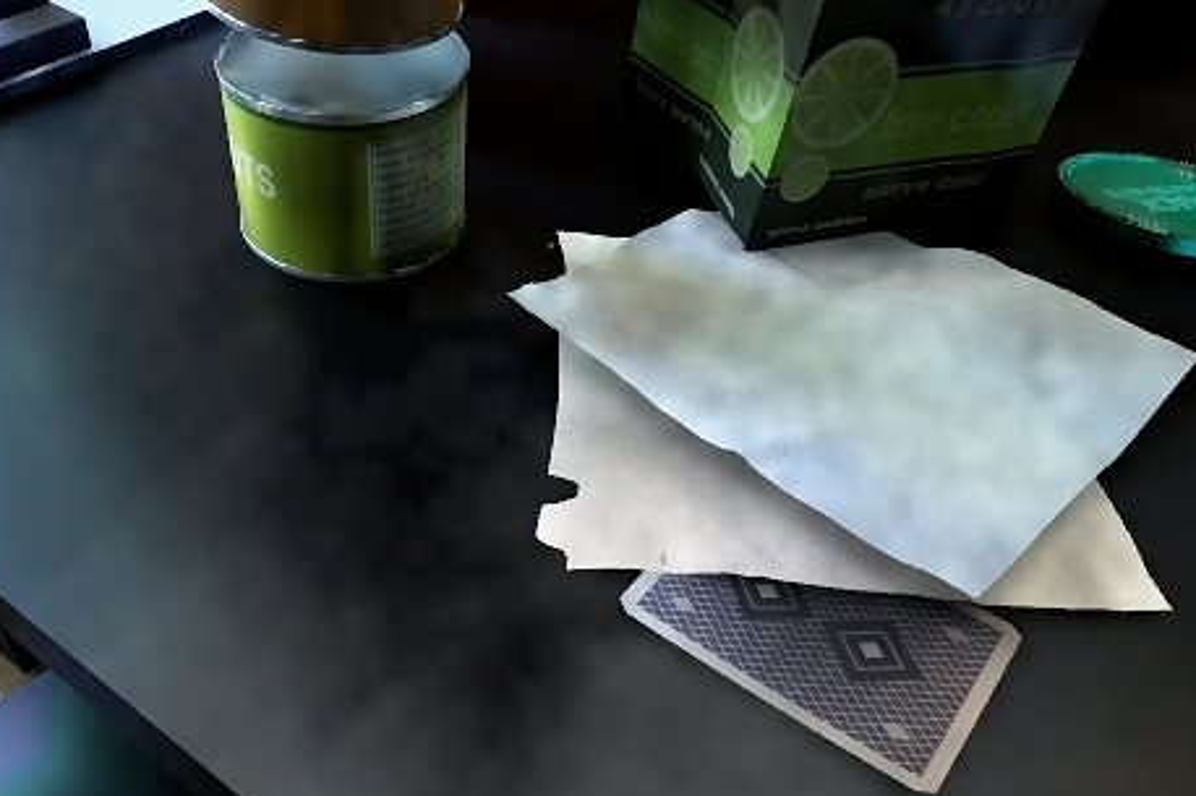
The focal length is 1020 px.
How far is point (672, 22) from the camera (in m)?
0.402
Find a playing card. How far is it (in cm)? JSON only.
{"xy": [826, 669], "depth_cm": 26.0}
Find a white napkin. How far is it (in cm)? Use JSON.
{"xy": [860, 421], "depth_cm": 30.9}
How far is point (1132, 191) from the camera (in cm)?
41.1
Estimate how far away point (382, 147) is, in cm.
32.9
